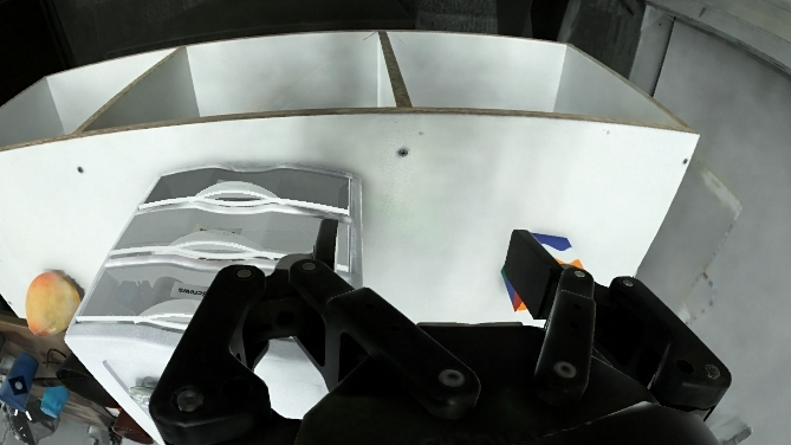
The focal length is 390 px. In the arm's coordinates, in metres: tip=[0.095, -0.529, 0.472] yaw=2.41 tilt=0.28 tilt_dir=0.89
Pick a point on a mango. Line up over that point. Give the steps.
Mango: at (52, 294)
Going straight down, the gripper lands at: (374, 26)
Gap right in the picture ≈ -0.377 m
Gap up in the picture ≈ -0.207 m
Picture right, in the arm's axes = (cos(yaw), sin(yaw)) = (cos(2.41), sin(2.41)) = (-0.744, 0.668)
Picture up, in the arm's axes = (-sin(yaw), cos(yaw)) = (-0.668, -0.744)
Move = gap right · picture right + gap up · picture up = -0.377 · (-0.744, 0.668) + (-0.207) · (-0.668, -0.744) = (0.419, -0.098) m
New position = tip + move = (0.095, -0.529) + (0.419, -0.098) = (0.514, -0.627) m
Distance to move = √(0.419² + (-0.098)²) = 0.430 m
Lined up before moving (within 0.02 m)? 0.430 ≥ 0.02, so no
